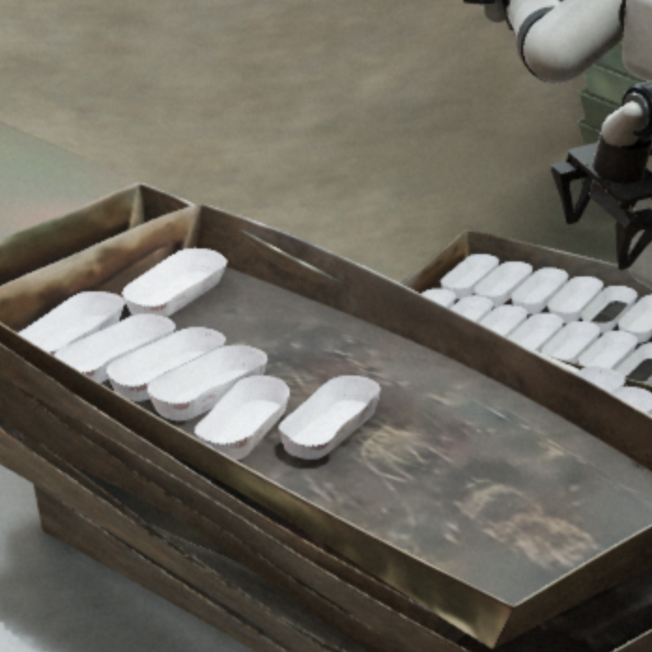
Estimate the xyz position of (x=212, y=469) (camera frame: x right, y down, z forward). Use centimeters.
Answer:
(-11.8, 14.9, 336.5)

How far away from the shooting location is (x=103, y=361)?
3602 millimetres

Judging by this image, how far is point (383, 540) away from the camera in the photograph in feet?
10.432

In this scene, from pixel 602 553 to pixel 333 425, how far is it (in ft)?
1.363

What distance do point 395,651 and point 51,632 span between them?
17.47 inches

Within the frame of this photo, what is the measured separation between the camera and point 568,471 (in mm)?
3403

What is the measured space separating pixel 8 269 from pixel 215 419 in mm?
416

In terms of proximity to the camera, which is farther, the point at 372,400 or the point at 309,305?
the point at 309,305

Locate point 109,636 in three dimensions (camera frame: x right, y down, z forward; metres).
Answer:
(-0.235, 0.336, 3.515)

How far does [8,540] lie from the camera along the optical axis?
3.678 meters

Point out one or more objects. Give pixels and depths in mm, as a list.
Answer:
- dark metal baking tray (589, 628): 3291 mm
- white paper cup (247, 404): 3508 mm

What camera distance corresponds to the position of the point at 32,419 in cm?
360.4

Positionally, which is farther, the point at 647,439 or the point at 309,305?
the point at 309,305

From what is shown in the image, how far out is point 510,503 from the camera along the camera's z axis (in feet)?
10.984

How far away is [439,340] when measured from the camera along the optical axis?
3.603m

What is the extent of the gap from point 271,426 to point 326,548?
0.573 ft

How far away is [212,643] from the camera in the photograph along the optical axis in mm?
3508
